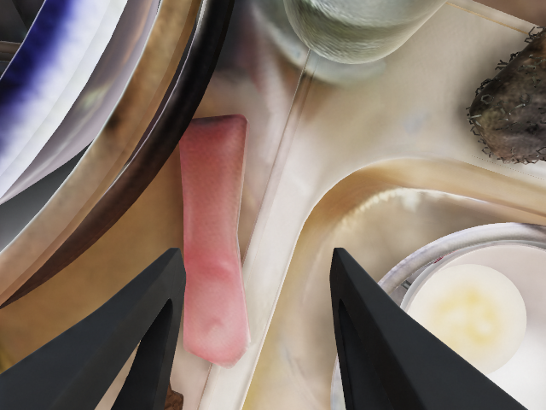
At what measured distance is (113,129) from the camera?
0.207 ft

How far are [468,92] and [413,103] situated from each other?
31mm

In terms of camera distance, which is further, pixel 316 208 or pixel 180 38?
pixel 316 208

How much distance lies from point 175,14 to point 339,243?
0.906 feet

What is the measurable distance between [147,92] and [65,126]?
2.3cm

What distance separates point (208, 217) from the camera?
0.164 m

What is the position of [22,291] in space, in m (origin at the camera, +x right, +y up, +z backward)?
(-0.077, -0.027, -0.100)

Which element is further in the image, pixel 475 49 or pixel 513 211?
pixel 513 211

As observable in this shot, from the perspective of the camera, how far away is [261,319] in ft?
0.599

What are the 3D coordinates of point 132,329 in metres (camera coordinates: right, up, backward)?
(-0.029, -0.026, -0.067)

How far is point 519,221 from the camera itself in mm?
303

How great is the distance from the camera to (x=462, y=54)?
0.170 metres

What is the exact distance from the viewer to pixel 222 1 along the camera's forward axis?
8.9 centimetres

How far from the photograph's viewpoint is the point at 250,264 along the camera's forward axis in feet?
0.579

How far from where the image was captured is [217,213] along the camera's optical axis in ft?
0.536

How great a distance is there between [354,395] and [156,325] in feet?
0.179
